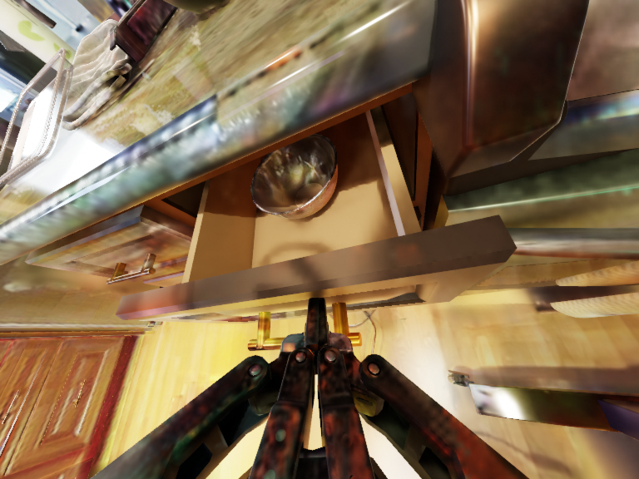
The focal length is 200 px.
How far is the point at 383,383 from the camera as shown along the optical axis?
0.08m

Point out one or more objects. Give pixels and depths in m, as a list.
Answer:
- clear container (36, 133): 0.255 m
- metal bowl (293, 195): 0.313 m

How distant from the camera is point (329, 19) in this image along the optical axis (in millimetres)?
89

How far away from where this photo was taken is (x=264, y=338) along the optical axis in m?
0.19

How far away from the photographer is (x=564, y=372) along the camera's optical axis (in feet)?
2.00

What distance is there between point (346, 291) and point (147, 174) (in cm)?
16.0

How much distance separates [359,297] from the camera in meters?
0.15

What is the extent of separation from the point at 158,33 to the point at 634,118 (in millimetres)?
446

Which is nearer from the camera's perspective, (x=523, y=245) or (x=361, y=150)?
(x=523, y=245)

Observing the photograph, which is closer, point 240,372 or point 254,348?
point 240,372

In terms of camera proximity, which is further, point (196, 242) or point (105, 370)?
point (105, 370)

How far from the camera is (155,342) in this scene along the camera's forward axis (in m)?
1.33

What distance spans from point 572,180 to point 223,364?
1.37 meters

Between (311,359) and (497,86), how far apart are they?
0.412 feet

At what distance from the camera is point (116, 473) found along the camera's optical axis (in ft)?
0.18

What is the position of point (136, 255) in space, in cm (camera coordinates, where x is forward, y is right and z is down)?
(31.6, -29.1, 2.6)

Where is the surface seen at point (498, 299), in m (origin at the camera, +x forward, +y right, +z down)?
(0.732, 0.661, 0.222)

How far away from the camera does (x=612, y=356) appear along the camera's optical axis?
58.5cm
